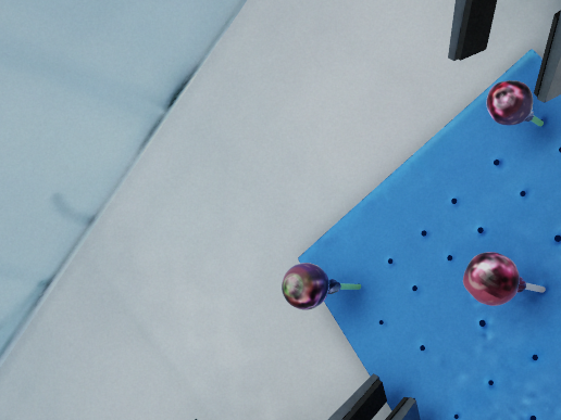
**I'm trying to tell which is farther from the camera, the point at (139, 405) or the purple lollipop near (314, 282).**
the point at (139, 405)

**I want to know how far the point at (24, 403) is from the camera.**
0.734m

**How do the point at (558, 119) and the pink lollipop near (500, 277) compare, which is closer to the camera?**
the pink lollipop near (500, 277)

**If you stretched a string from the purple lollipop near (314, 282) straight to the point at (466, 12), how long would it be?**
0.167m

**So which is further, the point at (290, 390) or the point at (466, 12)?**
the point at (290, 390)

**Judge whether the point at (320, 79) lies more than 0.3m away from the camera.**
yep

